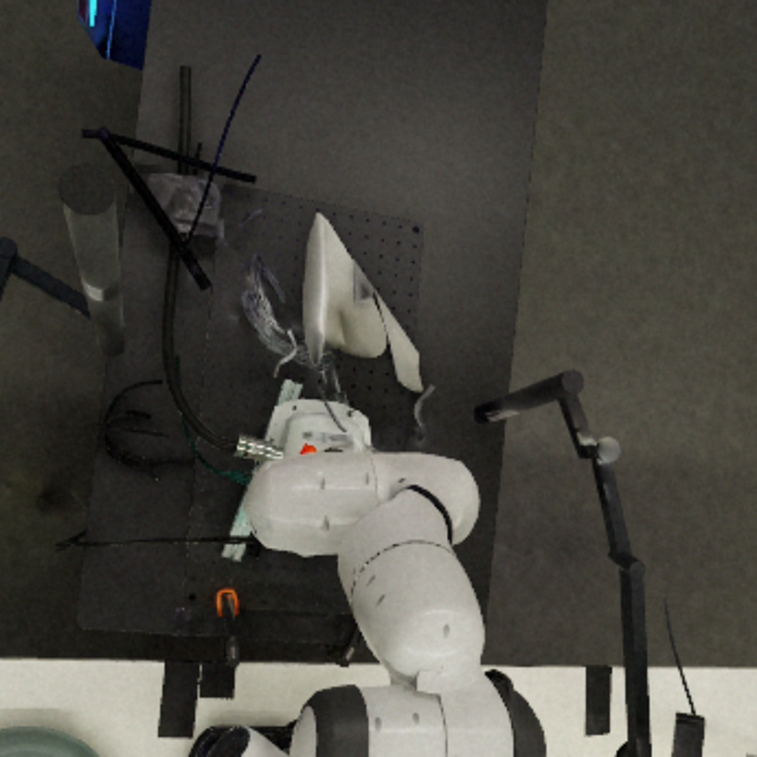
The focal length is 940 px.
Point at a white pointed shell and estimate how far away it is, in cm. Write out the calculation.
Location: (330, 301)
Edge pixels: (328, 221), (347, 352)
Size in the image = √((347 - 328)² + (352 - 221)²) = 132 px
Real size ≈ 19.6 cm
Depth = focal length · real size / size in the image = 940 · 19.6 / 132 = 139.6 cm
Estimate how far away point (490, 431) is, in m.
1.512
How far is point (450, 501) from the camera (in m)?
1.004
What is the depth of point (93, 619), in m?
1.306
